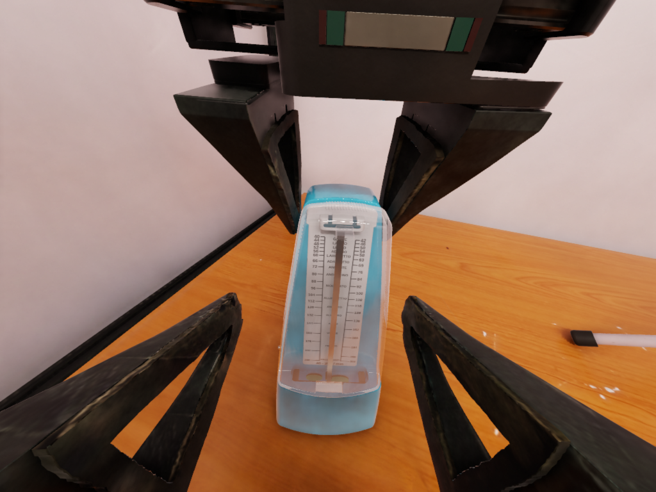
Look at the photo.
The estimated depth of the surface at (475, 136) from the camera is 5.5 cm.
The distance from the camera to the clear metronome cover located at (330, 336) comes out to 10.6 cm.
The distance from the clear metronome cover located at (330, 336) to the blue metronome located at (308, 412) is 9.4 cm.
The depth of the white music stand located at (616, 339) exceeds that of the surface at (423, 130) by 14.5 cm.
